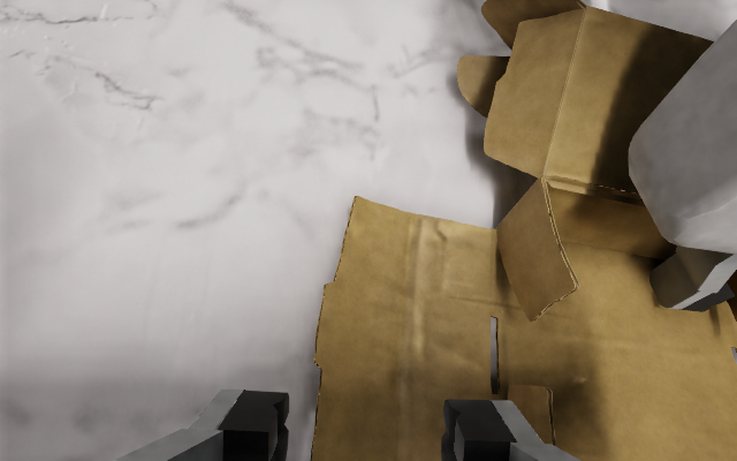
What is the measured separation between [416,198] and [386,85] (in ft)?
0.198

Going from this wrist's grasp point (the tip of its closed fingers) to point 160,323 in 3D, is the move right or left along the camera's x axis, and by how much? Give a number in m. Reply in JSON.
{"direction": "left", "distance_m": 0.070}

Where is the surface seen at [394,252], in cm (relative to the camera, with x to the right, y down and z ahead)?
(1.0, 0.9, 14.1)

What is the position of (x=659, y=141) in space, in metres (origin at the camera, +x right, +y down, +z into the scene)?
(0.084, -0.026, 0.105)

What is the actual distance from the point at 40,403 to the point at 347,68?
17.1 centimetres

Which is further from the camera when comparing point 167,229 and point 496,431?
point 167,229

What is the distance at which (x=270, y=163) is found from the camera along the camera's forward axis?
151 mm

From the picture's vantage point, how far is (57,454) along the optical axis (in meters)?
0.106

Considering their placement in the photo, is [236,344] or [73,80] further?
[73,80]

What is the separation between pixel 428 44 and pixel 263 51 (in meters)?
0.084

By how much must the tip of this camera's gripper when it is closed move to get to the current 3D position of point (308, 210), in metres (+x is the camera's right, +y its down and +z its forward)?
(-0.024, -0.053, 0.061)

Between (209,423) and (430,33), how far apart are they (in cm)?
19.7

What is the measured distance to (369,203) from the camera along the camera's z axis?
0.139 m

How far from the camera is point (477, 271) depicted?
0.145 m

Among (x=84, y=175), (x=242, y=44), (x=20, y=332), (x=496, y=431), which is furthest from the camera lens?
(x=242, y=44)

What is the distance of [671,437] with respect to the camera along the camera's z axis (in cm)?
13.2

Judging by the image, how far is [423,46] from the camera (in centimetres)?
18.8

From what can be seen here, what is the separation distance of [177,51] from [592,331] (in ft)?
0.698

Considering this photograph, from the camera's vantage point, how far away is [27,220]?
0.419 ft

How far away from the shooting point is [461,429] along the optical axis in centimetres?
6.9

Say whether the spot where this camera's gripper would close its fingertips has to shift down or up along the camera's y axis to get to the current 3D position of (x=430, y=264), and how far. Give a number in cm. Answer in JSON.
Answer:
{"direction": "up", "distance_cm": 3.1}

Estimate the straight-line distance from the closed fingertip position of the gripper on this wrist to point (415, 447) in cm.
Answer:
4.4

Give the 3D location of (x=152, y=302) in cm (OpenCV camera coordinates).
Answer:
(-7.4, 2.5, 12.5)

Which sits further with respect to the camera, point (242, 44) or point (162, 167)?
point (242, 44)

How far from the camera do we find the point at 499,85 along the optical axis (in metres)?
0.145

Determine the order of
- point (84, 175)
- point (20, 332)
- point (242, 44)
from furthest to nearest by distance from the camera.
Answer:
point (242, 44), point (84, 175), point (20, 332)

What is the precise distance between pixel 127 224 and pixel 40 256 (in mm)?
28
